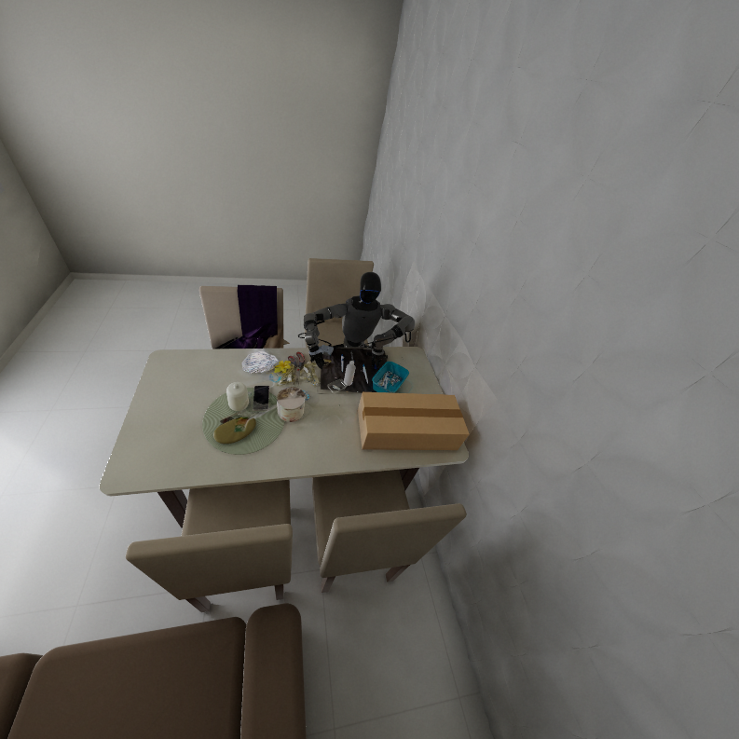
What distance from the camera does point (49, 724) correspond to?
40.48 inches

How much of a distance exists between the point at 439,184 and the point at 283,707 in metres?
2.352

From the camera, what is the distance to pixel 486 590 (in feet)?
5.149

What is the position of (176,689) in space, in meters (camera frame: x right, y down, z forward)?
(-0.692, 1.125, 1.145)

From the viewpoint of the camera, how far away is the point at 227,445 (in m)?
1.411

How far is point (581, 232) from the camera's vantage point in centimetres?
103.0

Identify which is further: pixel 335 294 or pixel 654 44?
pixel 335 294

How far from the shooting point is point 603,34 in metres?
0.926

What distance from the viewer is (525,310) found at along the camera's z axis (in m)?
1.262

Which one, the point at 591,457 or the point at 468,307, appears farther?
the point at 468,307

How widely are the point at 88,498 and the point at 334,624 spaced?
1.592 metres

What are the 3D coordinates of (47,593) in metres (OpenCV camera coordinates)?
(-1.607, 1.099, 1.534)

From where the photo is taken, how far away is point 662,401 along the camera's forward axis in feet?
2.776

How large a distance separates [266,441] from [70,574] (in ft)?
4.266

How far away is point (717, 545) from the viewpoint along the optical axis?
0.768 metres

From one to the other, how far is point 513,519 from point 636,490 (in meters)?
0.546

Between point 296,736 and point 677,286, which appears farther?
point 296,736
